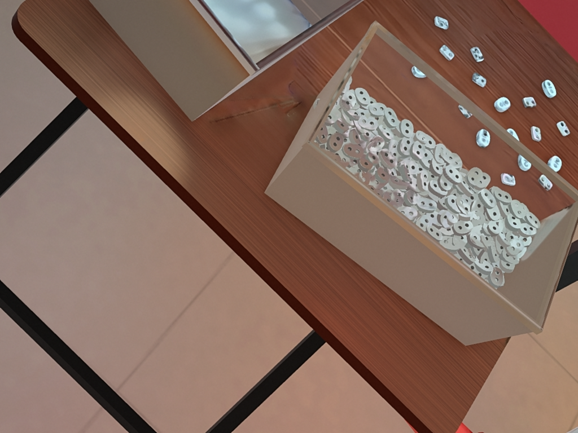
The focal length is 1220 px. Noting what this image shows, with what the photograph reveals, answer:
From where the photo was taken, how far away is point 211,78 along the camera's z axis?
1118 mm

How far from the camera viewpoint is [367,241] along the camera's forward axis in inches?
46.48

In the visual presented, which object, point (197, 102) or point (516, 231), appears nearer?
point (197, 102)

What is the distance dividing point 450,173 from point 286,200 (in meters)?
0.186

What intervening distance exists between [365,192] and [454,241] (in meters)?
0.179

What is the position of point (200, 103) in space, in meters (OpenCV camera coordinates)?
(-0.084, -0.107, 1.157)

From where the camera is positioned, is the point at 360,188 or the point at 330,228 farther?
the point at 330,228

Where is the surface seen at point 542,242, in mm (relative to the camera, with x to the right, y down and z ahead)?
(264, 27, 1274)

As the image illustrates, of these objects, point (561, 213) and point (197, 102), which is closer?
point (197, 102)

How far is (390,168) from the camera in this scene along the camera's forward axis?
4.109 feet

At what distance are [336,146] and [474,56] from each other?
29.8cm

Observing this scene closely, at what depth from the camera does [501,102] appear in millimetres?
1432

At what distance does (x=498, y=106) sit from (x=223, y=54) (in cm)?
45.9

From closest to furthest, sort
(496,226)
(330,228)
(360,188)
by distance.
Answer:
(360,188), (330,228), (496,226)

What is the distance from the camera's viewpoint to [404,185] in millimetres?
1248

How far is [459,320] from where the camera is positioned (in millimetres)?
1217

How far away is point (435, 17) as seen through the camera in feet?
4.726

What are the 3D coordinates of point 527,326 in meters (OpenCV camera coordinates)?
(0.227, 0.105, 1.161)

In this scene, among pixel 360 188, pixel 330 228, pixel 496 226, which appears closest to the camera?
pixel 360 188

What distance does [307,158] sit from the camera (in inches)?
44.14

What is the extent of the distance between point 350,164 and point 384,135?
4.7cm

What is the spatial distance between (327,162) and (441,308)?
0.697ft

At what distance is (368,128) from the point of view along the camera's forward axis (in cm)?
124.9
